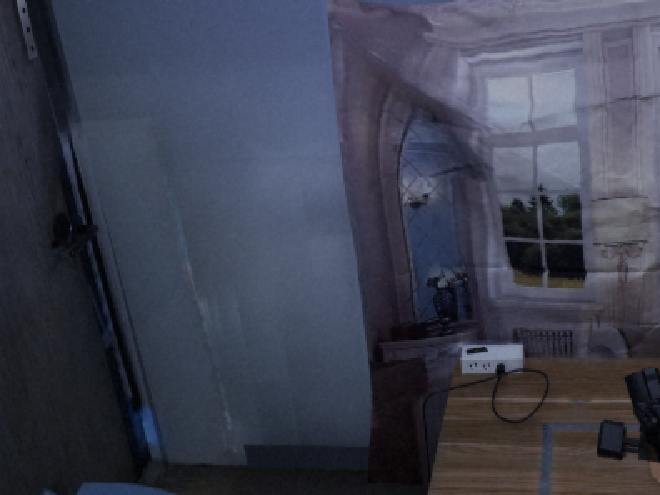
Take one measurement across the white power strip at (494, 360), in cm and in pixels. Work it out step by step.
Real size: about 14.4 cm
Endpoints: (460, 360), (524, 360)
Apparent size = 524 - 460 = 64 px
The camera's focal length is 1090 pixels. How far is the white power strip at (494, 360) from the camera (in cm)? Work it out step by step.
Distance = focal length * real size / apparent size = 1090 * 14.4 / 64 = 245.2 cm
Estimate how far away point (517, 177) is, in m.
2.232
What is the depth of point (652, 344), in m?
2.466
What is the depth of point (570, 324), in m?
2.454
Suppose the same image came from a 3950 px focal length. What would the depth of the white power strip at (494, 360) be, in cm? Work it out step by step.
Distance = focal length * real size / apparent size = 3950 * 14.4 / 64 = 888.8 cm
